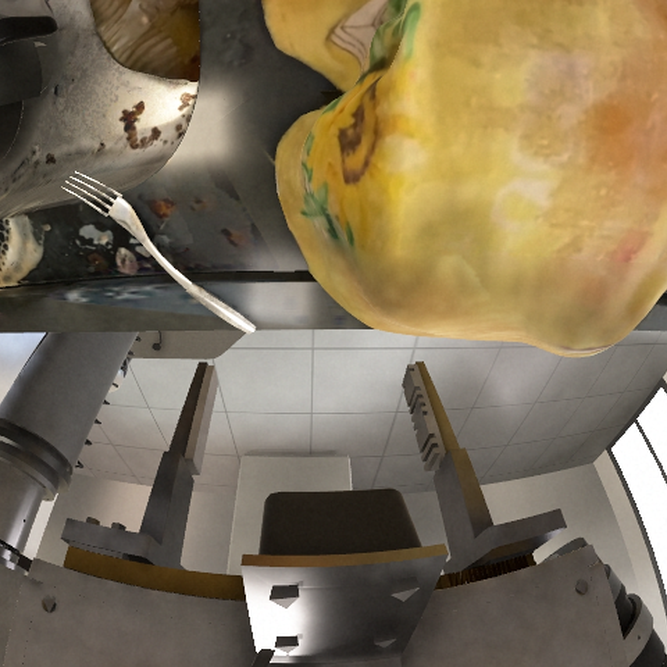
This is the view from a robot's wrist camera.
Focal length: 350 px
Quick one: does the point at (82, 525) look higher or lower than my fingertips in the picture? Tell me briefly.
In the picture, the point at (82, 525) appears lower than the fingertips.

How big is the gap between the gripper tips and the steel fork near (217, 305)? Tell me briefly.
Something like 179 millimeters.

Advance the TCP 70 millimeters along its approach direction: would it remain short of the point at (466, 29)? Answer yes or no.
no

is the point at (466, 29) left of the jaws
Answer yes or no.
no

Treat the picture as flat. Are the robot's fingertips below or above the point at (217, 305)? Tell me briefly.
In the picture, the robot's fingertips are below the point at (217, 305).

